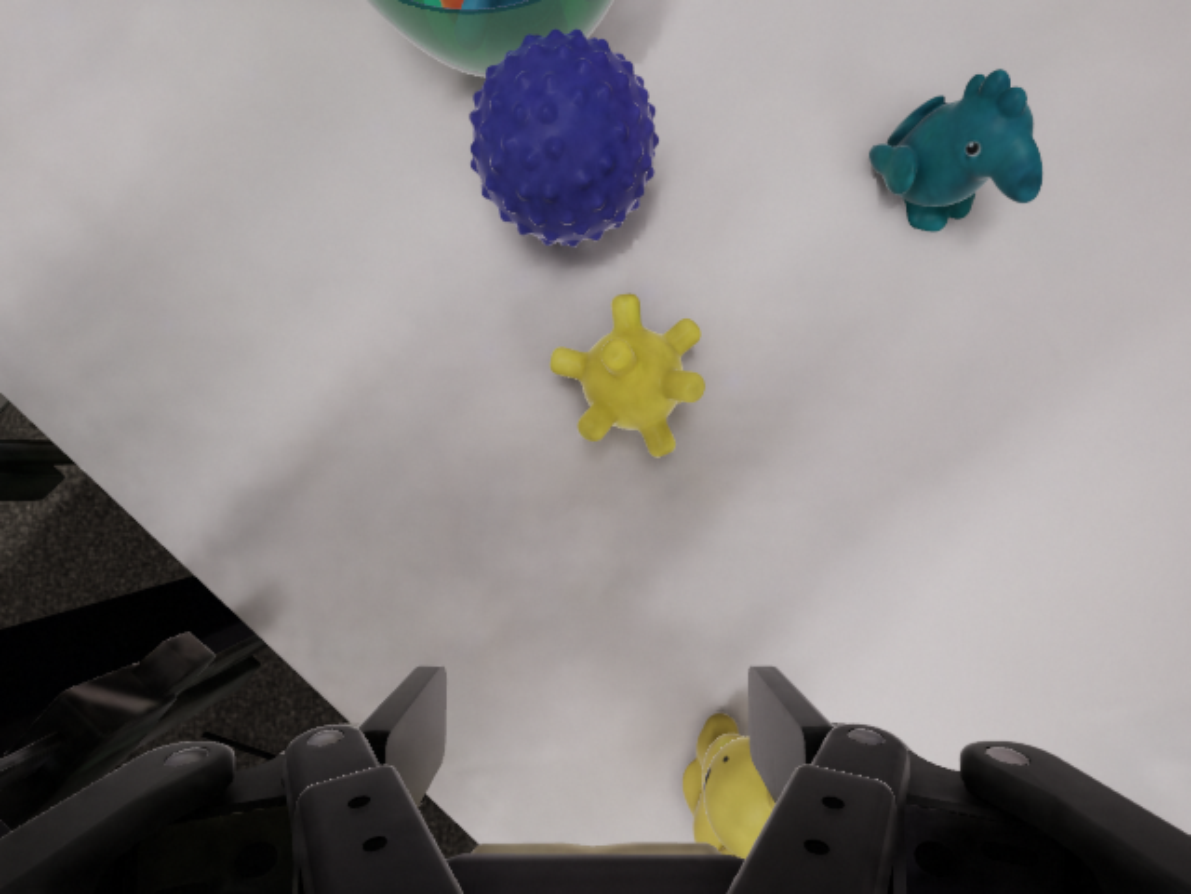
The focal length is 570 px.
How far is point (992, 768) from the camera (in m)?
0.08
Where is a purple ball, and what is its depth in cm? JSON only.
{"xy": [546, 155], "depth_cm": 22.7}
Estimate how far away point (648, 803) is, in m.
0.29
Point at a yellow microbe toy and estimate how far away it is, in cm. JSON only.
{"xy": [616, 367], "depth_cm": 23.5}
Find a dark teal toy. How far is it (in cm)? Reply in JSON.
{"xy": [992, 123], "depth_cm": 23.9}
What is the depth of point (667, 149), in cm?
30.4
